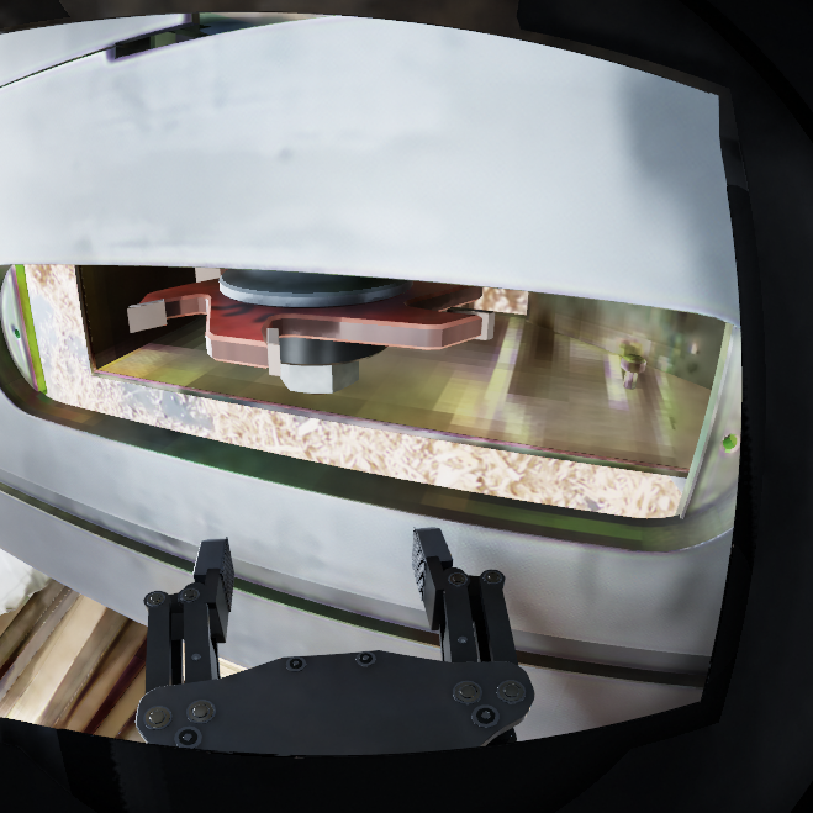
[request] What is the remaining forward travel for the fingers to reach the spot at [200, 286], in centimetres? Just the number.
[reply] 10.6
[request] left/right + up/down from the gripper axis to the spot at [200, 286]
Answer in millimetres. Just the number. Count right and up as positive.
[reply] [-50, 63]
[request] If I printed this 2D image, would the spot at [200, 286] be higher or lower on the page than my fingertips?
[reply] higher
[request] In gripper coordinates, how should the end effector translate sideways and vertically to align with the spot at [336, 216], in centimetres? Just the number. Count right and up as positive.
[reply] [0.7, 10.0]
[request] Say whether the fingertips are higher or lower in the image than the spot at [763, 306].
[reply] lower
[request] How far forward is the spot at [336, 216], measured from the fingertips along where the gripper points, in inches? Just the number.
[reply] 1.6
